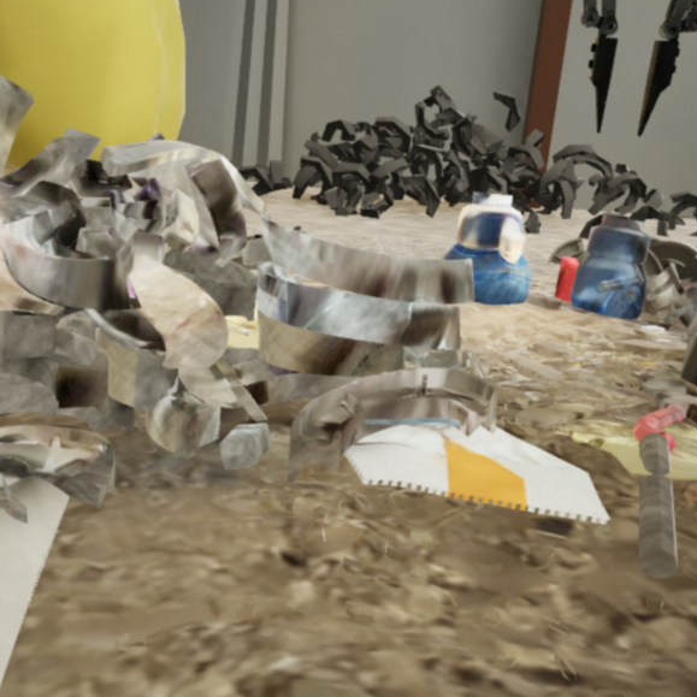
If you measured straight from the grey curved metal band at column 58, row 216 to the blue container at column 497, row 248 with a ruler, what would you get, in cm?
49.6
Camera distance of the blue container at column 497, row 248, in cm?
77.9
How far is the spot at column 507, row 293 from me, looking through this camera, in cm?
77.8
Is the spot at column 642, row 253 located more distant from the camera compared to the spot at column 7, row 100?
yes
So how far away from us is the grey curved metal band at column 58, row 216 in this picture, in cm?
40.0
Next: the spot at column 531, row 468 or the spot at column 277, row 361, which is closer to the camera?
spot at column 531, row 468
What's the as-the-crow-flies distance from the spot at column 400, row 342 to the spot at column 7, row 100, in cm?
25.8
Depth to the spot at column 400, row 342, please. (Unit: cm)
42.7
